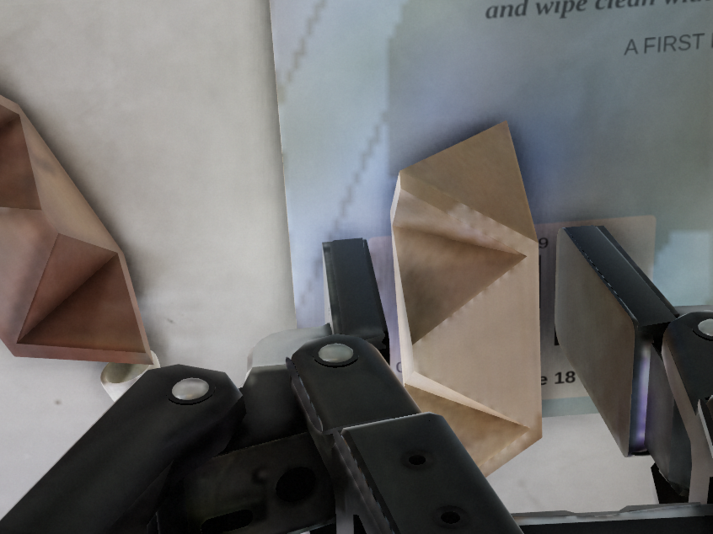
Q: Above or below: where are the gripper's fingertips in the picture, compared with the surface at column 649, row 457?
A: above
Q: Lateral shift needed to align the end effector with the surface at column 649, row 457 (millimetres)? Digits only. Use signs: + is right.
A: +49
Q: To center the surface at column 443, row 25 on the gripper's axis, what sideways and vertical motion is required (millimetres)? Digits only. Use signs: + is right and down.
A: (-4, -43)
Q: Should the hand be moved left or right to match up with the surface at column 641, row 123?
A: right
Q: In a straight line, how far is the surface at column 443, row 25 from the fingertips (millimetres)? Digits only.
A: 44
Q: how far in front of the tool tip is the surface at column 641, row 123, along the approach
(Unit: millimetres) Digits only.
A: 8
